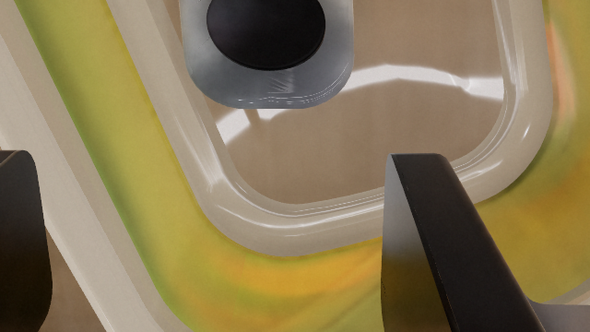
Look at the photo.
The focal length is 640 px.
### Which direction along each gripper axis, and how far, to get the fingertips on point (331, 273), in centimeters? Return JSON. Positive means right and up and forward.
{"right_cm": 2.0, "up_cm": -5.5, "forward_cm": 7.9}

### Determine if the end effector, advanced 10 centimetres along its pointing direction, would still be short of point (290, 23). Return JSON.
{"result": false}

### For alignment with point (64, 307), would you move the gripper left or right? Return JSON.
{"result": "left"}

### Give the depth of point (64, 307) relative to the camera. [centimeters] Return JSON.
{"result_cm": 20.4}

